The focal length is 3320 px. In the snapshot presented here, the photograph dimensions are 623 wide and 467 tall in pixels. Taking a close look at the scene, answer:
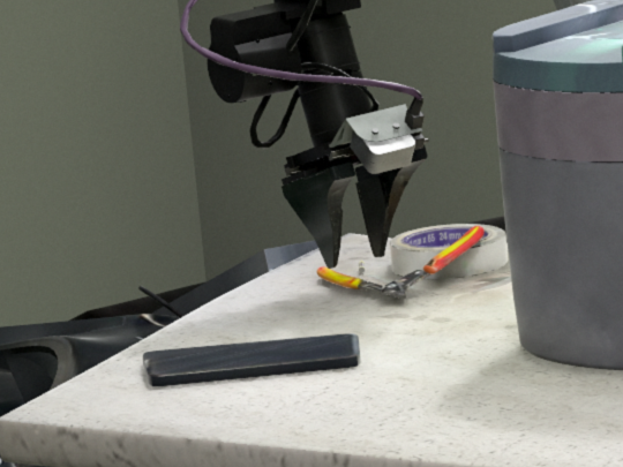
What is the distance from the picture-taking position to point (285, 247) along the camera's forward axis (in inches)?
152.29

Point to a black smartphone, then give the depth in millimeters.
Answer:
[174,361], 2648 millimeters

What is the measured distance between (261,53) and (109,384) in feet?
1.065

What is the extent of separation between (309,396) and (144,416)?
12.8 cm

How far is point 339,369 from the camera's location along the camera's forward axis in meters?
2.615

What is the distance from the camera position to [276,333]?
274.5 centimetres

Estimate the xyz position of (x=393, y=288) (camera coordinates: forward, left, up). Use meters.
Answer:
(2.814, -0.070, -0.047)

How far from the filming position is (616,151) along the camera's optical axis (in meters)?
2.484

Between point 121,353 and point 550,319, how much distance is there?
38.2cm

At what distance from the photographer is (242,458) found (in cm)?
243.8

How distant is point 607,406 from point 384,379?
0.679 ft

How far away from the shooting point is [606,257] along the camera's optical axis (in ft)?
8.231

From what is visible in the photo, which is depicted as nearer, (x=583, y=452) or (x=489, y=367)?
(x=583, y=452)

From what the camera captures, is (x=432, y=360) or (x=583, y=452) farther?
(x=432, y=360)

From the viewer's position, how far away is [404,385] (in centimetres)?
255.0

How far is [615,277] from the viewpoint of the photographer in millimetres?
2509

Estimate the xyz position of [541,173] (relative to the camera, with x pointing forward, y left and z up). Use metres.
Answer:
(2.528, -0.175, 0.046)

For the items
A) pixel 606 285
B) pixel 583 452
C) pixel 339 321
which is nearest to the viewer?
pixel 583 452
